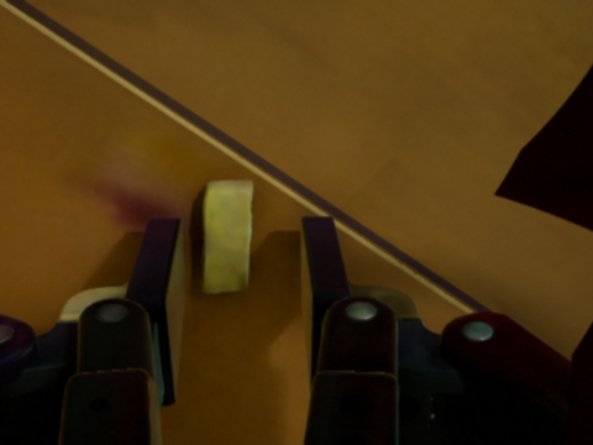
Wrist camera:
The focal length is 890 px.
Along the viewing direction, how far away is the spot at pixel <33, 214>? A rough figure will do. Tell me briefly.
I'd say 8 inches.
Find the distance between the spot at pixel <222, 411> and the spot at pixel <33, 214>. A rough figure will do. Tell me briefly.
I get 3 inches.
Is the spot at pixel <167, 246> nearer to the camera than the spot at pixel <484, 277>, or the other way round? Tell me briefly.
Looks like the spot at pixel <167, 246>.
